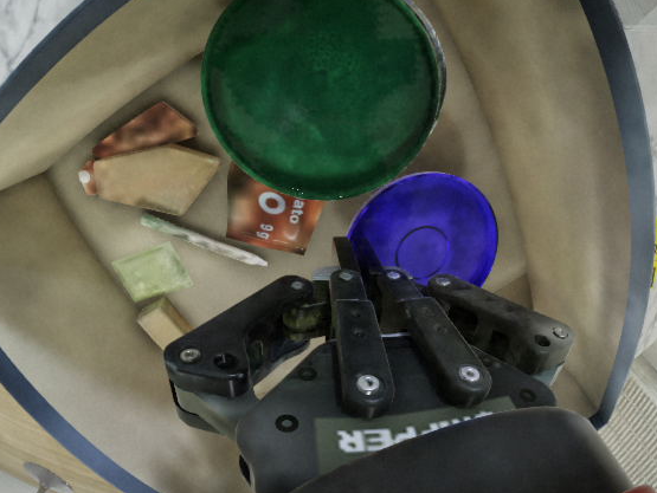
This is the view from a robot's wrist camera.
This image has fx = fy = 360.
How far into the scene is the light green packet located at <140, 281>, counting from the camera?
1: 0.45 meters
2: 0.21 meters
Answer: 2: 0.21 meters
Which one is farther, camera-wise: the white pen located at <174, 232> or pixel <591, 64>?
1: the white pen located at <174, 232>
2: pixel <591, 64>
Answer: 1: the white pen located at <174, 232>
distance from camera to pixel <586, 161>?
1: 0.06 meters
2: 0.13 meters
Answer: 2: 0.13 meters
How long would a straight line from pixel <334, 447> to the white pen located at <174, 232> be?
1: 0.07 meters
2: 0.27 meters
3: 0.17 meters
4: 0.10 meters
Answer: 3: 0.17 meters
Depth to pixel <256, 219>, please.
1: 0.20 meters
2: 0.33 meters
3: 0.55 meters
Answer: 1: 0.20 meters
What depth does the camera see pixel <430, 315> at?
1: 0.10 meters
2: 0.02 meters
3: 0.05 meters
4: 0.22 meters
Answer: 1: 0.10 meters
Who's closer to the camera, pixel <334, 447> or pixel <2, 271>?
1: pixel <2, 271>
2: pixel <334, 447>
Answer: 2: pixel <334, 447>
